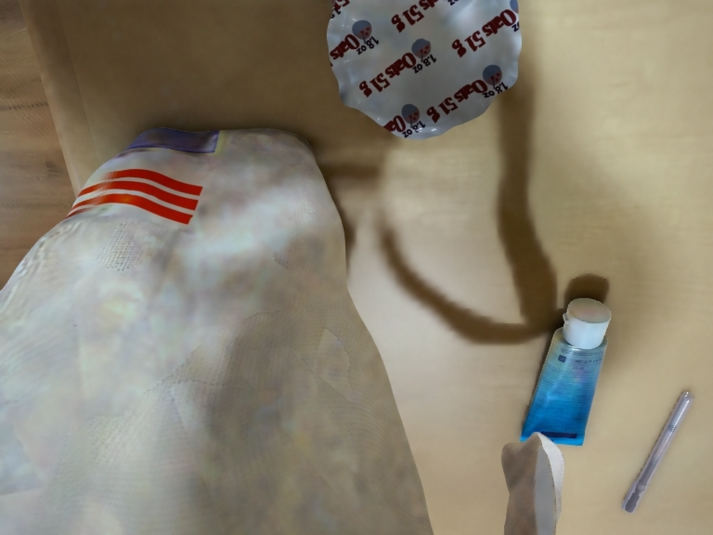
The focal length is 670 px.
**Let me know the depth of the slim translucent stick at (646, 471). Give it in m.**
0.583

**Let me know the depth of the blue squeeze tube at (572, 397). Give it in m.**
0.534

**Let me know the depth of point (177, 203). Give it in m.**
0.385

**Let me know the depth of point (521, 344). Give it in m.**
0.533

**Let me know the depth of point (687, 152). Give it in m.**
0.444

